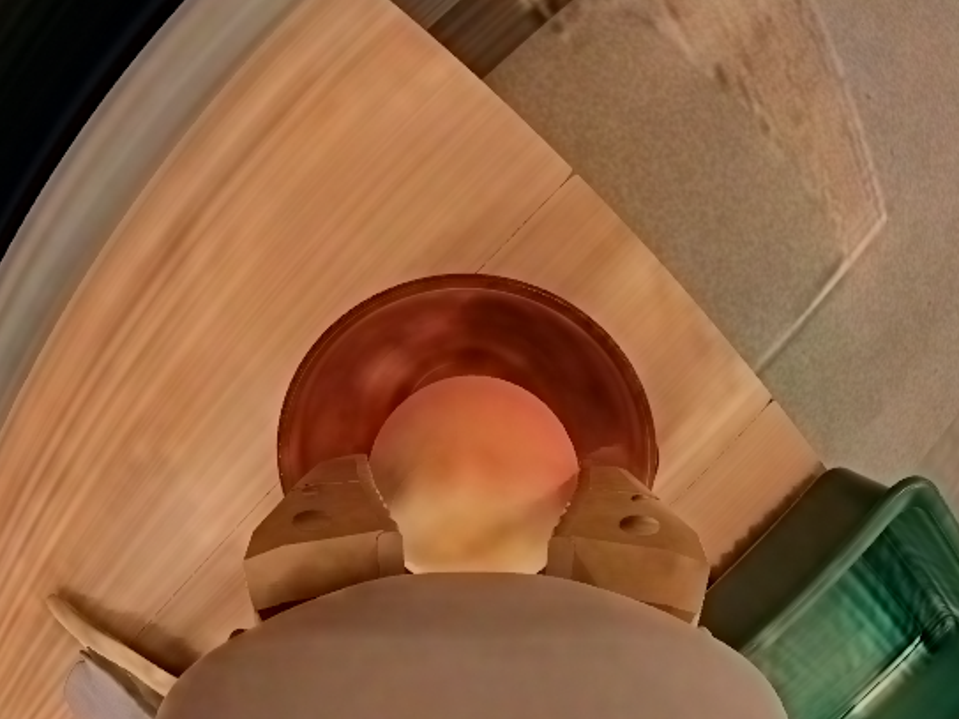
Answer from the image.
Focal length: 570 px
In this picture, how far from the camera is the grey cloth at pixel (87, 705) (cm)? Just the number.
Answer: 30
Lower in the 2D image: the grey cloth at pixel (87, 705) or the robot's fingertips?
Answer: the grey cloth at pixel (87, 705)
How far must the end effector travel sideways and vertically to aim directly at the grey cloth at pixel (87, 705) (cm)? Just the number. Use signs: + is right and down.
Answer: (-29, 24)
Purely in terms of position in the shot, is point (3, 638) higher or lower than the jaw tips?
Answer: lower
